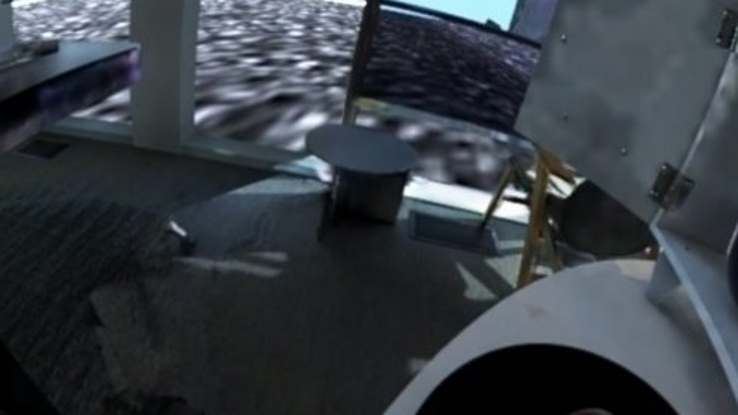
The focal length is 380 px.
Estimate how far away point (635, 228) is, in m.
1.196
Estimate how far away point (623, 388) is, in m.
0.178
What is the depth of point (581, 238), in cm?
128.4
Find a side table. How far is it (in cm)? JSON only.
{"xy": [366, 170], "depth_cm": 129.7}
